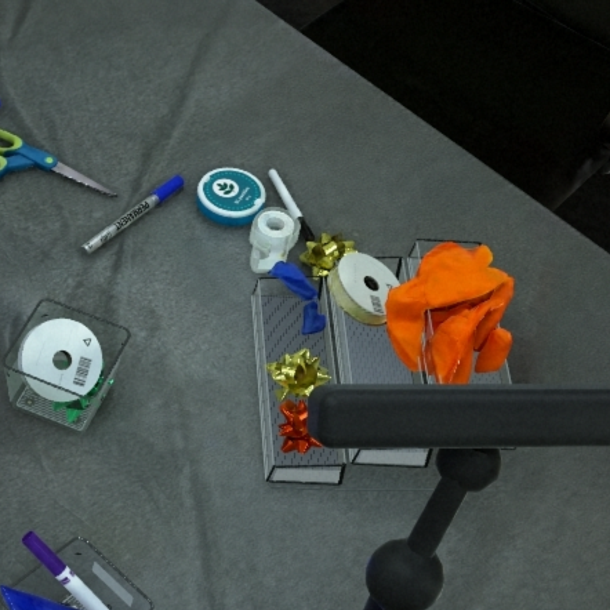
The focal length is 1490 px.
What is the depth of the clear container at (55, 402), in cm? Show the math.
Real span ~ 11.6 cm
Edges: (39, 417), (81, 310)
Span in the image = sqrt((81 - 39)**2 + (417 - 310)**2) = 115 px
Depth = focal length * real span / span in the image = 1490 * 11.6 / 115 = 150.3 cm
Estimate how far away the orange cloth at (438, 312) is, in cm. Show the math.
Real span ~ 11.6 cm
Edges: (385, 310), (502, 315)
Span in the image = sqrt((502 - 385)**2 + (315 - 310)**2) = 117 px
Depth = focal length * real span / span in the image = 1490 * 11.6 / 117 = 147.7 cm
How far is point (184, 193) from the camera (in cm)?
172.8
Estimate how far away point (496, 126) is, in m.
2.23
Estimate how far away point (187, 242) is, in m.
1.68
